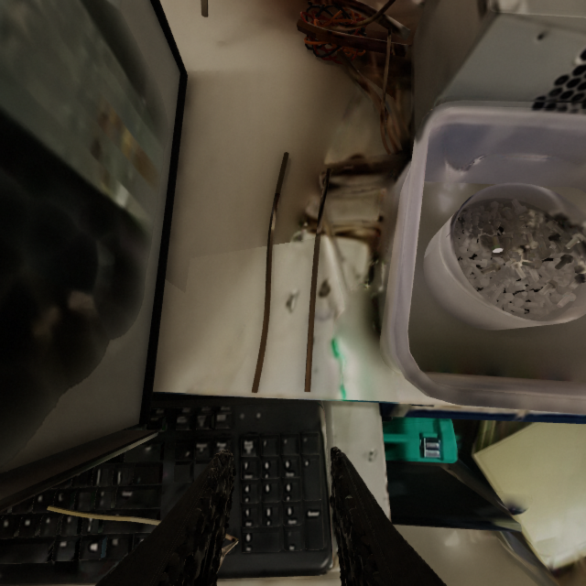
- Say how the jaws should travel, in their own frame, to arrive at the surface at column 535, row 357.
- Right: 17.7 cm, down: 1.8 cm, forward: 9.7 cm
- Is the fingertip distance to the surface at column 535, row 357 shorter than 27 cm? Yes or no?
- Yes
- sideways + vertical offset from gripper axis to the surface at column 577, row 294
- Right: 18.8 cm, up: 3.1 cm
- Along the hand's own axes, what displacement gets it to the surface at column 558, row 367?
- Right: 19.1 cm, down: 2.3 cm, forward: 9.3 cm
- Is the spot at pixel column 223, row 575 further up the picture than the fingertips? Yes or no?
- No
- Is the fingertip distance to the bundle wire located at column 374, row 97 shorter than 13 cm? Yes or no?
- No
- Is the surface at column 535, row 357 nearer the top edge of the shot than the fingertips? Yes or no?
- Yes
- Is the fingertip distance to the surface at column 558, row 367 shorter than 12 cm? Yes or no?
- No
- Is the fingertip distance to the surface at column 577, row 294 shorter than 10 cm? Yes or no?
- No
